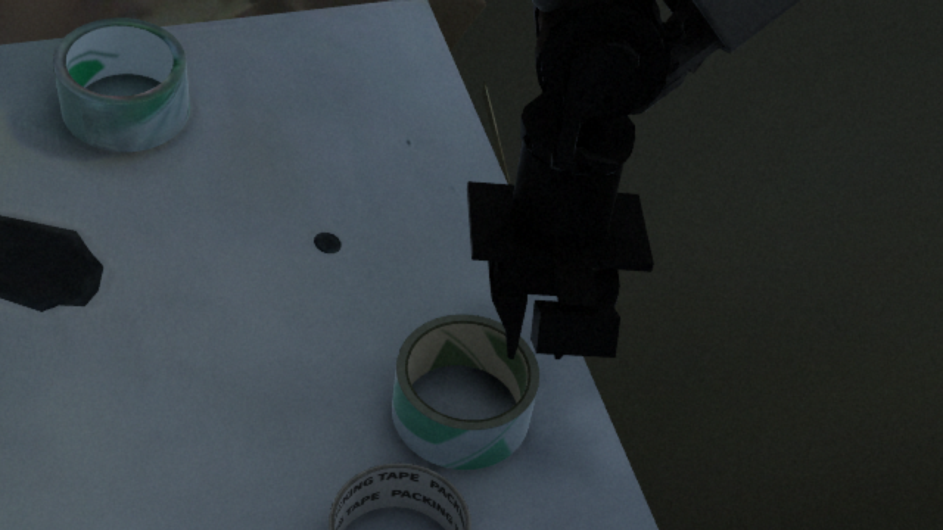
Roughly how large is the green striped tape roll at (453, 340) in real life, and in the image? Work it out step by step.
Physical span ≈ 10.1 cm
Opposite edges: (457, 469), (474, 315)
Span in the image = √((474 − 457)² + (469 − 315)²) = 155 px
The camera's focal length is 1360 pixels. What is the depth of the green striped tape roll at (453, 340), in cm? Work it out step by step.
Depth = focal length × physical span / span in the image = 1360 × 10.1 / 155 = 88.6 cm
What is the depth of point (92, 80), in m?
1.022
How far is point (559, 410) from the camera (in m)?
0.906
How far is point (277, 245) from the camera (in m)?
0.957
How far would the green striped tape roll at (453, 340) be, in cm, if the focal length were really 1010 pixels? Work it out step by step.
Depth = focal length × physical span / span in the image = 1010 × 10.1 / 155 = 65.8 cm
